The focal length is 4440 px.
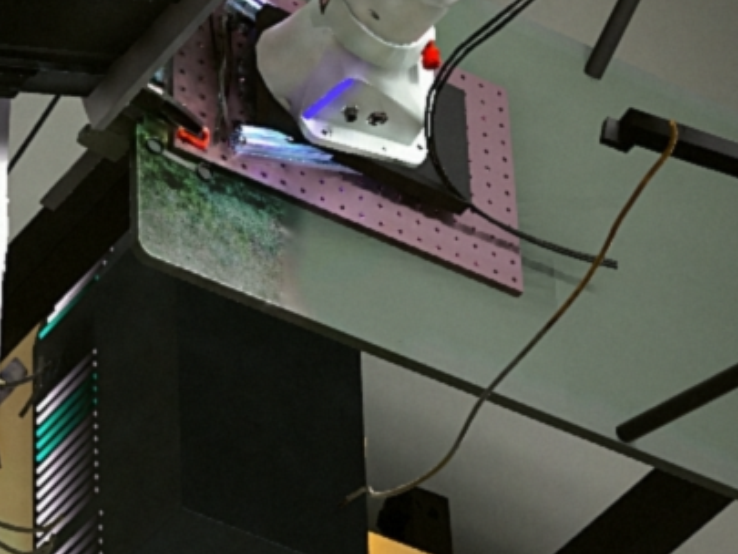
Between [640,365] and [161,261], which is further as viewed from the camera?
[640,365]

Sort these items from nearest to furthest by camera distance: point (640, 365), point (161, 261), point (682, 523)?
point (161, 261) < point (640, 365) < point (682, 523)

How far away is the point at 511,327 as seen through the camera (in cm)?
487.5

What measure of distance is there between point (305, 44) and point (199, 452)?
1.964 feet

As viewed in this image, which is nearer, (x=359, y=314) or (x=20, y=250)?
(x=359, y=314)

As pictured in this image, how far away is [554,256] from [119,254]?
676 millimetres

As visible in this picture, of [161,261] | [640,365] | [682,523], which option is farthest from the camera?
[682,523]

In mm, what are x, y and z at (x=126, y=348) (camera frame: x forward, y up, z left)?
(5320, -86, 290)

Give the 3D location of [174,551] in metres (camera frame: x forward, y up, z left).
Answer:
(5.119, -0.316, 0.224)

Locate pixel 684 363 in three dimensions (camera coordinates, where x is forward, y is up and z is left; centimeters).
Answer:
(501.9, -9.7, -35.4)

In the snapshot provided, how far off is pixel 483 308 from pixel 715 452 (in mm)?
318

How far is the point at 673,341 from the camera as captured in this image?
5030 millimetres

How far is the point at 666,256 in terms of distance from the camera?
16.782 feet

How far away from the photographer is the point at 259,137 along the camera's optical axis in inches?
187.35

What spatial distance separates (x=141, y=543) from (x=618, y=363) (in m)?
0.601

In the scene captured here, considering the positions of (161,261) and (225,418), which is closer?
(161,261)

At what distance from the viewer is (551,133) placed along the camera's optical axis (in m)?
5.121

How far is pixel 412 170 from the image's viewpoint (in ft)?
15.894

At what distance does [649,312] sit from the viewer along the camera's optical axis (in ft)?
16.522

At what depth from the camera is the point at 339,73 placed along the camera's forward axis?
15.531 ft

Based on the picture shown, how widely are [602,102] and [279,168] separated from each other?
0.577 meters

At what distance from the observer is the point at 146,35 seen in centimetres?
451.8

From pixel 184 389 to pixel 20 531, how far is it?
255 millimetres
